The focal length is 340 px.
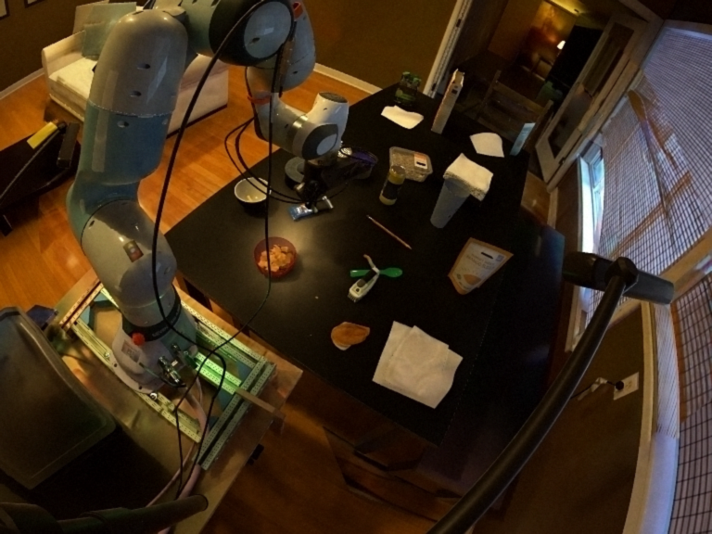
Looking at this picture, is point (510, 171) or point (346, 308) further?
point (510, 171)

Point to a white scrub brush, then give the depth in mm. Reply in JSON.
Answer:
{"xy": [374, 273], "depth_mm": 897}

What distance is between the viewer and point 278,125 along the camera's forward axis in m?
0.653

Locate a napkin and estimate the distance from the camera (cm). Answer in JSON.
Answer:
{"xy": [410, 118], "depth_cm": 159.4}

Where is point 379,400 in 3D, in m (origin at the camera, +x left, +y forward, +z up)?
(-0.057, 0.761, -0.319)

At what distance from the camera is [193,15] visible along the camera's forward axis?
25.8 centimetres

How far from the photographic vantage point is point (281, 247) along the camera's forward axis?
36.25 inches

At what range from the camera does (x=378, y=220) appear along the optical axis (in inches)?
43.67

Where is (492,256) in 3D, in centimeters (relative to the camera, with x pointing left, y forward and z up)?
(-39.1, 90.5, 3.0)

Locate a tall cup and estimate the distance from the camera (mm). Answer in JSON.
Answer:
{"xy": [447, 198], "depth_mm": 1036}

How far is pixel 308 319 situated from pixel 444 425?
440 millimetres

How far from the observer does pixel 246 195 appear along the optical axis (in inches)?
40.43

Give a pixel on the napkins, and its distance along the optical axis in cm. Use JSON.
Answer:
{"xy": [412, 362], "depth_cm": 83.3}

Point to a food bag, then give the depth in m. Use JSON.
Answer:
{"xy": [469, 264], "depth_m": 0.936}

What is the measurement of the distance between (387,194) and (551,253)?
117.6cm

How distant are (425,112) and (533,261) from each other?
39.48 inches

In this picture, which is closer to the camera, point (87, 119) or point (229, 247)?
point (87, 119)

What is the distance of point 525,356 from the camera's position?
1.260m

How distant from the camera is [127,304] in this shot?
351 millimetres

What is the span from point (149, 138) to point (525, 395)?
1.401 m

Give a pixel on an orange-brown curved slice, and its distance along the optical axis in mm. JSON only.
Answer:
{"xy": [349, 331], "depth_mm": 841}

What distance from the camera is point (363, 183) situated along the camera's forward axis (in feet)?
3.959
